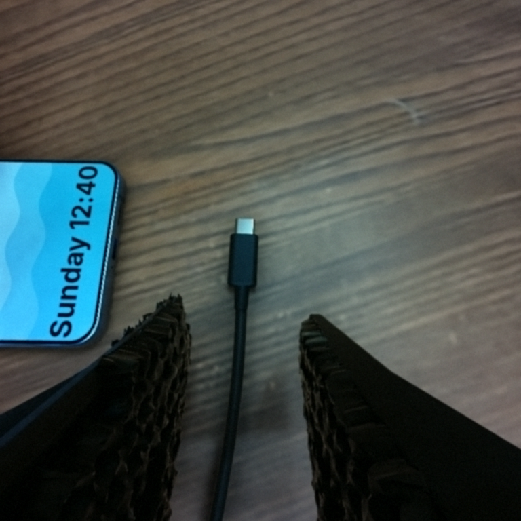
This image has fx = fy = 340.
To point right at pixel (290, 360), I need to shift 0.5 inches right and 1.4 inches down.
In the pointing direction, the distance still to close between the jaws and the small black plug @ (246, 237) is 2.1 inches.
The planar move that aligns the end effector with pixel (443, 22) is 3.8 inches right and 3.3 inches up.
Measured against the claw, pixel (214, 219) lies left.
